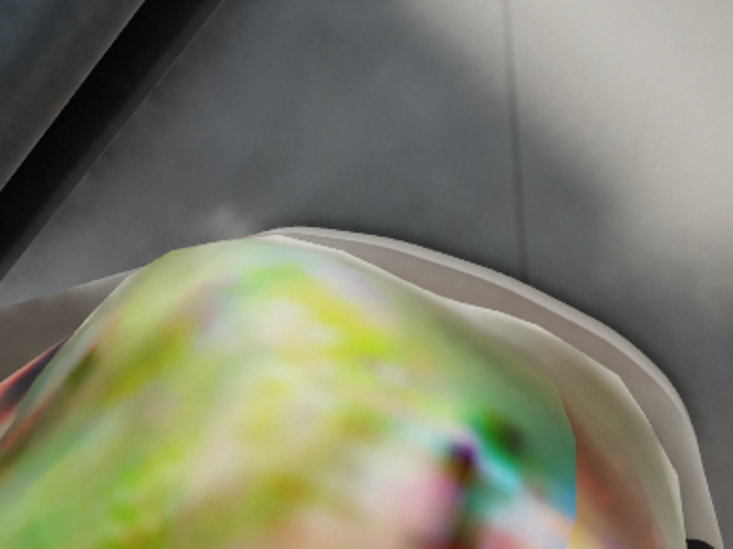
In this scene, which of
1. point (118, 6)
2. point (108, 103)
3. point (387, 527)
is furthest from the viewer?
point (108, 103)

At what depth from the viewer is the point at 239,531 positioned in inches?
2.88

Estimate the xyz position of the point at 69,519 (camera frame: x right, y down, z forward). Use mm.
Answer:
(-19, 16, 77)

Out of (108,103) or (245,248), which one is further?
(108,103)

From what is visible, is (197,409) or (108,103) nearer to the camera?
(197,409)

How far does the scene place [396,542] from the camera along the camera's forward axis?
7.2 cm

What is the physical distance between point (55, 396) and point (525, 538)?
0.04 metres

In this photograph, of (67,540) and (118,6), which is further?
(118,6)

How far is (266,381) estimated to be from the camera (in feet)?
0.26

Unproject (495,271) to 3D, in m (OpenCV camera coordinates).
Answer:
(0.071, -0.002, 0.653)

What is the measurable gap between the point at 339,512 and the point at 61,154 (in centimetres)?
55.2

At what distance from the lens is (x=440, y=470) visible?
7.4 cm

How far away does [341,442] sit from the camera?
75 millimetres

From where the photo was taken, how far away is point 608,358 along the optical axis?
0.59 meters

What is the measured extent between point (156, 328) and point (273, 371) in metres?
0.01

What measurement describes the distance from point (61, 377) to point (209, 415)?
0.02 metres

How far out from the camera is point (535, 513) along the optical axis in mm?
75

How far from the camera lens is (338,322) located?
8.1 centimetres

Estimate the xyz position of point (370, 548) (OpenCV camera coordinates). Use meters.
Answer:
(0.000, 0.016, 0.072)

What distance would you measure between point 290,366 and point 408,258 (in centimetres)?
54.7

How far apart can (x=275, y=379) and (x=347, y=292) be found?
0.034ft

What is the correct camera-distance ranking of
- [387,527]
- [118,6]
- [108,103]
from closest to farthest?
1. [387,527]
2. [118,6]
3. [108,103]

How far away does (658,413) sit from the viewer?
559mm
